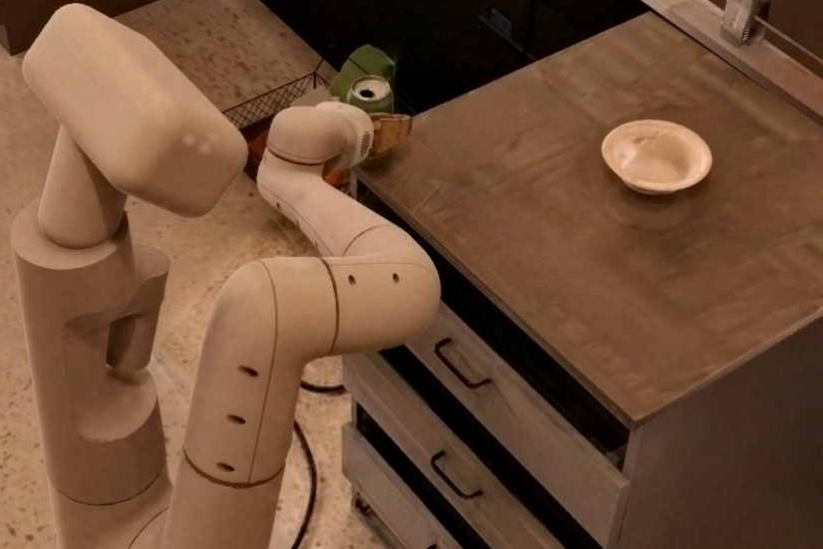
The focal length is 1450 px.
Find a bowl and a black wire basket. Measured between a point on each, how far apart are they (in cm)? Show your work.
Bowl: pixel (659, 151), depth: about 207.7 cm
Black wire basket: pixel (258, 128), depth: about 353.6 cm
Gap in the image plane: about 64.3 cm
Depth gap = 353.6 - 207.7 = 145.9 cm
Straight-line distance = sqrt(gap in the image plane^2 + depth gap^2) = sqrt(64.3^2 + 145.9^2) = 159.4 cm
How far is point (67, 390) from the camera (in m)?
1.51
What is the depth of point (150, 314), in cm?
154.2
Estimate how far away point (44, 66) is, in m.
1.39
